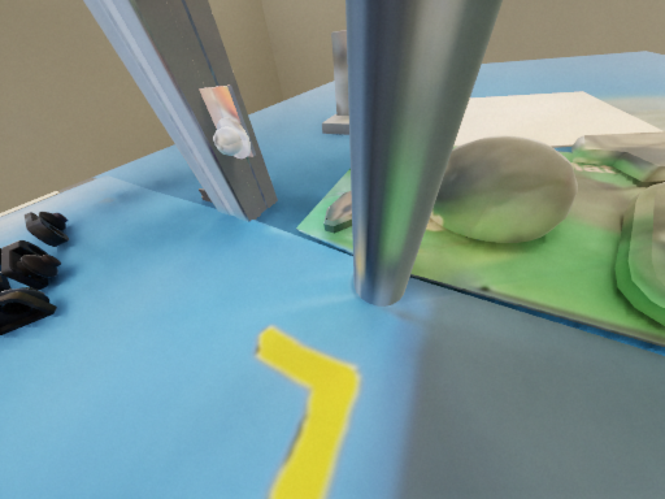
nearer the camera, pixel column 50, row 313 or pixel column 594, row 129 - pixel column 50, row 313
sensor-to-pixel column 607, row 243 distance - 10.8 cm
pixel column 35, row 226 camera distance - 14.8 cm
d(pixel column 529, row 264, pixel column 35, row 226) - 33.7 cm
pixel column 30, row 263 camera depth - 12.2 cm
pixel column 529, row 264 camera range - 10.4 cm
distance camera to pixel column 568, row 265 - 10.1 cm
pixel column 594, row 129 to pixel column 30, row 263 dist - 50.9 cm
